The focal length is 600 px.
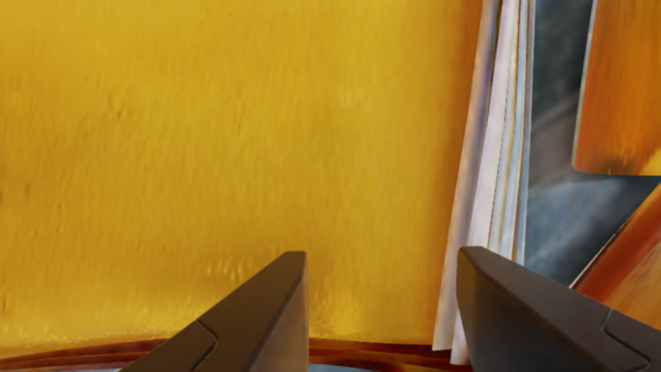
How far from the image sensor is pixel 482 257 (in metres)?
0.101

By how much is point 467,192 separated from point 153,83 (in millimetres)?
105

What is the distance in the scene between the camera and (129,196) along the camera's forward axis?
19.4cm

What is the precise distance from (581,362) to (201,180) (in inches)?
5.75

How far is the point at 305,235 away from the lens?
0.625 feet

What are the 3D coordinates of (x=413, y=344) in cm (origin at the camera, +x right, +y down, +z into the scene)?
(2.5, 4.8, 18.3)

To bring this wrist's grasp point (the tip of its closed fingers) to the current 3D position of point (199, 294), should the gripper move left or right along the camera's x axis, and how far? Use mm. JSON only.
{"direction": "left", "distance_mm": 52}

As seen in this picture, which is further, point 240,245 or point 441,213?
point 240,245

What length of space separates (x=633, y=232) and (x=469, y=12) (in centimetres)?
8.4

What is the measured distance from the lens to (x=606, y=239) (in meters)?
0.201

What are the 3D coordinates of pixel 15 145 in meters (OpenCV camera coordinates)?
(-0.100, -0.013, 0.192)

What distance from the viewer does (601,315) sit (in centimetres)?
7.5

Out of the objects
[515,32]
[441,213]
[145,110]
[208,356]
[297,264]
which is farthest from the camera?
[145,110]

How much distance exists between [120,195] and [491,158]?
117 millimetres

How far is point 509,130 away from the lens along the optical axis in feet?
0.505

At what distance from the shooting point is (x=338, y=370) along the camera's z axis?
205 millimetres

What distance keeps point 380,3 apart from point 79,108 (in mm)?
100

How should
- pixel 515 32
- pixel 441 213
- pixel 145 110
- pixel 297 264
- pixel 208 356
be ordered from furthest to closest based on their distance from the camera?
pixel 145 110 → pixel 441 213 → pixel 515 32 → pixel 297 264 → pixel 208 356

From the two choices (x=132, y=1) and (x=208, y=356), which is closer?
(x=208, y=356)

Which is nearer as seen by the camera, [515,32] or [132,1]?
[515,32]

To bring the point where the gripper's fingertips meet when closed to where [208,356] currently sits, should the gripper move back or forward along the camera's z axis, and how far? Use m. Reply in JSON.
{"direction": "back", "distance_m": 0.046}

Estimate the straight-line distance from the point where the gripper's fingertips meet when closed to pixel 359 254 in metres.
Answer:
0.074

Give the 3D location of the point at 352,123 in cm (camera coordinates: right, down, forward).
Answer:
(0.7, -1.9, 18.5)

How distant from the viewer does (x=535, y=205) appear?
20.1cm

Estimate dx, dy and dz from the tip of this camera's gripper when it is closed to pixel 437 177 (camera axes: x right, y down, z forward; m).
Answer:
(0.021, -0.019, 0.060)

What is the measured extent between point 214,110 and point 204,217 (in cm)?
3.4

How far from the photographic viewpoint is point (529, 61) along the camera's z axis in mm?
154
